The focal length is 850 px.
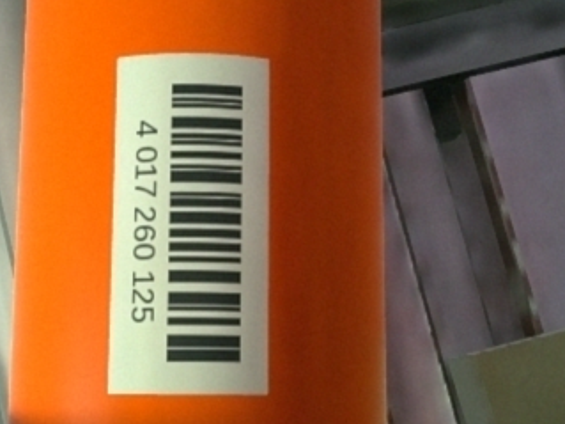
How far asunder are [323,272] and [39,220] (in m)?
0.033

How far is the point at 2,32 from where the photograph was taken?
0.147 metres

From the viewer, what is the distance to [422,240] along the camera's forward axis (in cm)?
16.1

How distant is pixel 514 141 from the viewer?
0.545 ft

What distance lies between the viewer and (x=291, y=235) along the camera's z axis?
94 mm

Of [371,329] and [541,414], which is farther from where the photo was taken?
[541,414]

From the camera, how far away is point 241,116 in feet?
0.310

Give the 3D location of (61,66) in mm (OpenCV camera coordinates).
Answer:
(-26, -17, 101)

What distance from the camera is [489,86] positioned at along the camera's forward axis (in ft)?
0.552

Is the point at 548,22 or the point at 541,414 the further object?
the point at 548,22

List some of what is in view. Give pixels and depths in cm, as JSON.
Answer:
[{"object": "orange bottle", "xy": [147, 291], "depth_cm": 9.0}]

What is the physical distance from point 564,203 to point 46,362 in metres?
0.108

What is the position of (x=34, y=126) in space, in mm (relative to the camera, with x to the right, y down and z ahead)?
(-30, -10, 103)

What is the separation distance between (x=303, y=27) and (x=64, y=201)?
0.034 metres

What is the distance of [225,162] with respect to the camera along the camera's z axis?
93mm

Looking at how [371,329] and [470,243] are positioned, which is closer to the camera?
[371,329]

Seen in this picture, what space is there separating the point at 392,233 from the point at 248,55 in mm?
55

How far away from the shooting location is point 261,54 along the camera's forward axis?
0.097m
